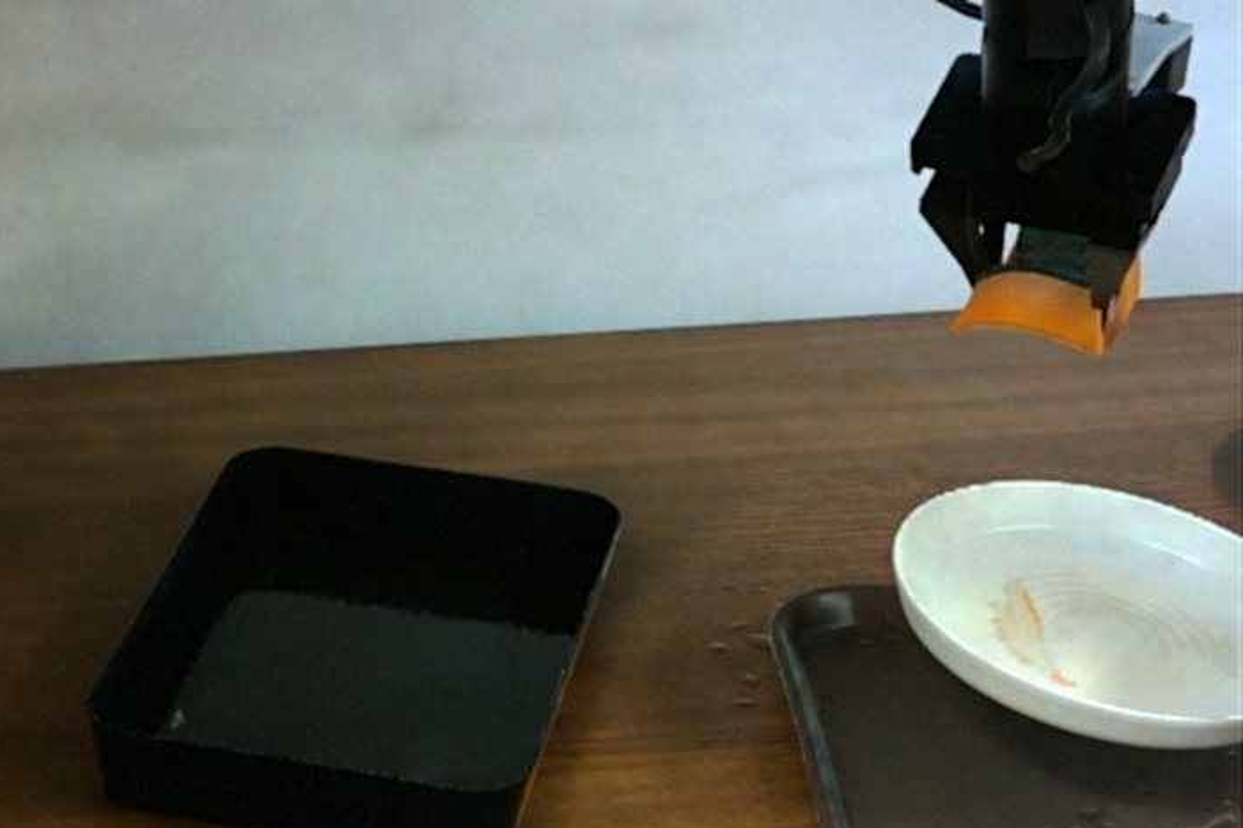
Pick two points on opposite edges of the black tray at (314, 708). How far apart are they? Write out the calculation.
True span: about 19.0 cm
Edge pixels: (138, 612), (567, 686)
Span in pixels = sqrt((567 - 138)^2 + (686 - 612)^2) = 435 px
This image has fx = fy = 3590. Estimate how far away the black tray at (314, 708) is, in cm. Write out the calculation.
Depth = focal length * true span / span in pixels = 3590 * 19.0 / 435 = 156.8 cm
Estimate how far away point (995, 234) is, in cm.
150.5
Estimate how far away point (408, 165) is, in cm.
182.0
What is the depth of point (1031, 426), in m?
1.82
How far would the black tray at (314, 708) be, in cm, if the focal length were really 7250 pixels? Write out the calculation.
Depth = focal length * true span / span in pixels = 7250 * 19.0 / 435 = 316.7 cm
